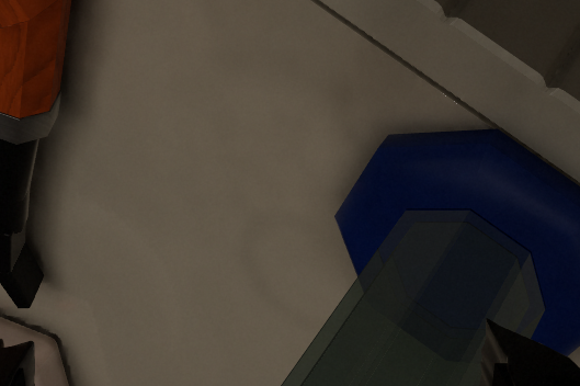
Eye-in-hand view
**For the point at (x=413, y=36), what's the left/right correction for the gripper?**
right: 2.8 cm

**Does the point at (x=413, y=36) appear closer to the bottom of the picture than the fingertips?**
no

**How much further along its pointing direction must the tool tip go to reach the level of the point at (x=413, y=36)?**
9.4 cm

